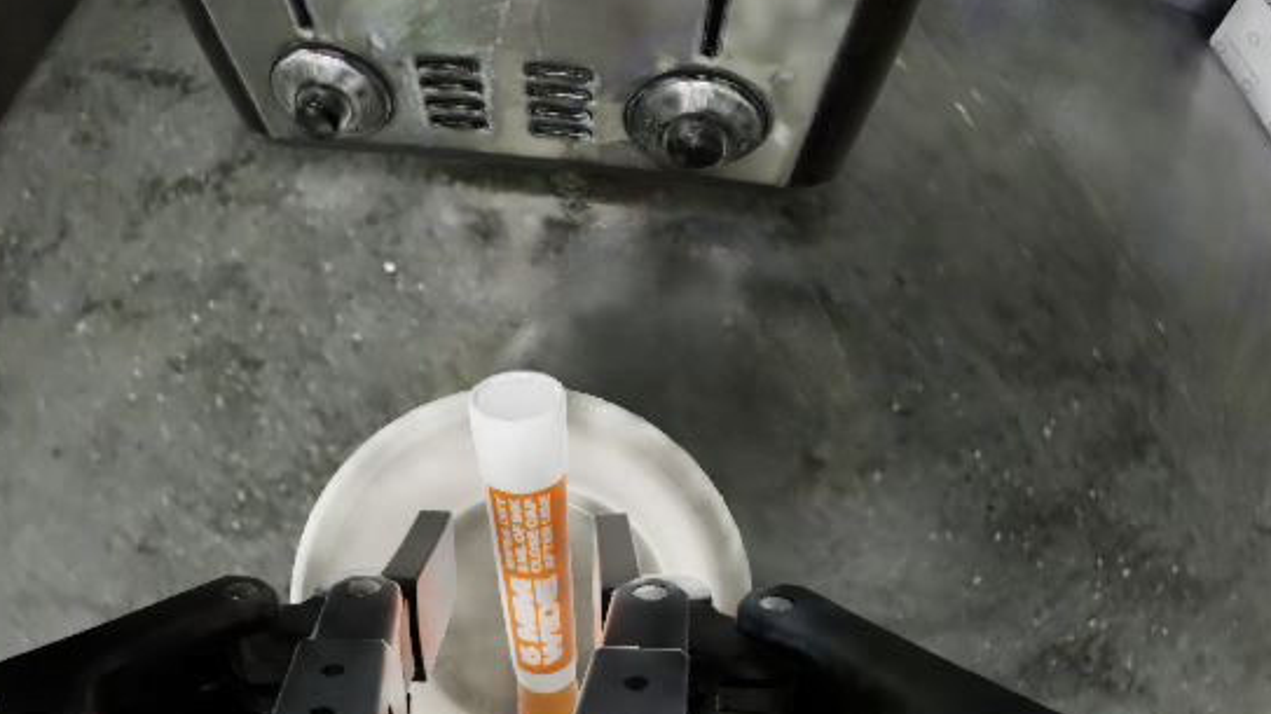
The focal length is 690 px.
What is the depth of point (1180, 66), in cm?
33.7
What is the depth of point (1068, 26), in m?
0.35
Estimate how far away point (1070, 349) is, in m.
0.24
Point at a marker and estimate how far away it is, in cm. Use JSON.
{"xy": [518, 520], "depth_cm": 13.1}
